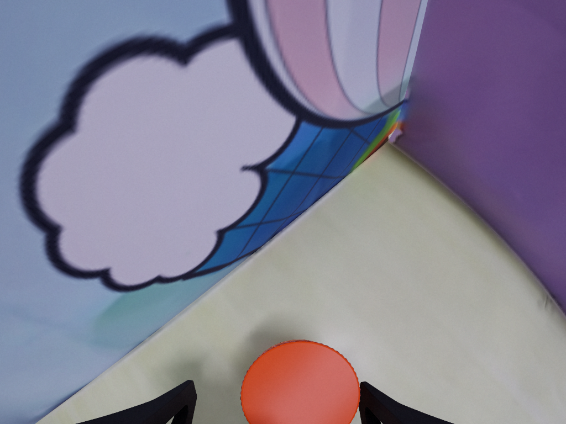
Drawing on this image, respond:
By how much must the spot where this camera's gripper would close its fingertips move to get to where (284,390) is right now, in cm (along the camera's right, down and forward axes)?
(0.4, -2.2, -2.4)

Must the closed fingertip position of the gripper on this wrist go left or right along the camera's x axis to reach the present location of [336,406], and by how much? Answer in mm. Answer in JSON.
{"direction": "right", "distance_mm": 26}

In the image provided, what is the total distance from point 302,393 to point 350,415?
0.024 meters

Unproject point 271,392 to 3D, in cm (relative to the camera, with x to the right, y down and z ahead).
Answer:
(-0.5, 7.5, 9.0)

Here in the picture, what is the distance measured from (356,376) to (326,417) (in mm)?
22

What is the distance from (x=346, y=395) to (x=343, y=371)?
0.011 meters

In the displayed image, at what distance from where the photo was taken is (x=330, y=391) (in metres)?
0.090

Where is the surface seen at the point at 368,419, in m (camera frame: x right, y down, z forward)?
(0.042, 0.102, 0.095)

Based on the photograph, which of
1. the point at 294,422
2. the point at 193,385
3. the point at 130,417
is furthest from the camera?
the point at 193,385

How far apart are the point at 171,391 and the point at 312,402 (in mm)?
65

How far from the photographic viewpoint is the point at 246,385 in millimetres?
92

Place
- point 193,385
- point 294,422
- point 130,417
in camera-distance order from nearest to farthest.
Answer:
point 130,417, point 294,422, point 193,385

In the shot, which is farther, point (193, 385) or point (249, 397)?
point (193, 385)

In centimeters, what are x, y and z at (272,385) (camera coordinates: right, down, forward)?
(-0.4, 7.2, 9.2)

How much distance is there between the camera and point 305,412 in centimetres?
8.6

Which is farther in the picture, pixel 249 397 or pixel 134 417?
pixel 249 397

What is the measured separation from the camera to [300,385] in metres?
0.092

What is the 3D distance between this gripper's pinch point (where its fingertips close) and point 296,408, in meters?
0.033

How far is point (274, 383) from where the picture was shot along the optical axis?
0.303 feet

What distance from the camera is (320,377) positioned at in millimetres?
93

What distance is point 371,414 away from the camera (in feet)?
0.319

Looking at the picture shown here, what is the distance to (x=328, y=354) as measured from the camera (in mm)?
98

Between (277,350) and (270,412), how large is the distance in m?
0.028

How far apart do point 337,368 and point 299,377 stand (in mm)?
17

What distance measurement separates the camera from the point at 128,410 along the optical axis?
6.7cm

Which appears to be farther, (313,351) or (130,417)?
(313,351)
